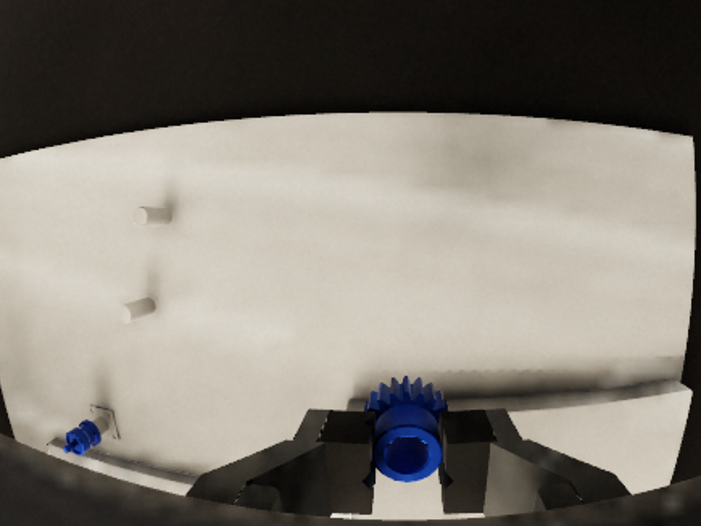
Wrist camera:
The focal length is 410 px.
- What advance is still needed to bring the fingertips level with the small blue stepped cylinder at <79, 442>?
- 0.040 m
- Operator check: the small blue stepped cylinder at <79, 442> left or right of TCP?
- Left
